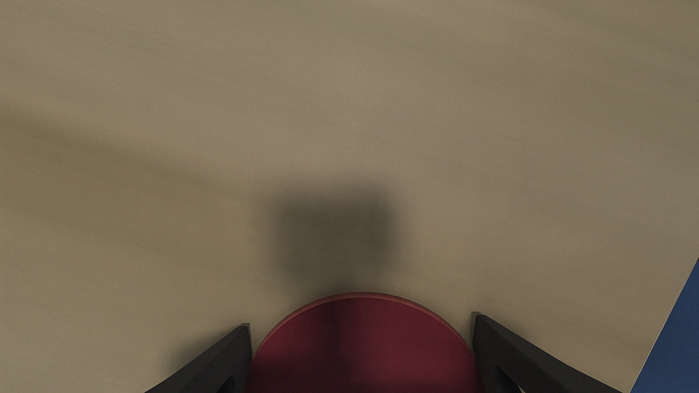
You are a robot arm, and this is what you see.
What distance is the spot at (216, 357) from the camera at (cm)?
=> 8.1
Depth reading at the spot at (440, 376) (cm)?
=> 10.3
At what distance from the camera does the spot at (414, 323) appear (cm)?
=> 10.1
Between the spot at (538, 365) and the spot at (321, 346), which is further from where the shot was taken?
=> spot at (321, 346)
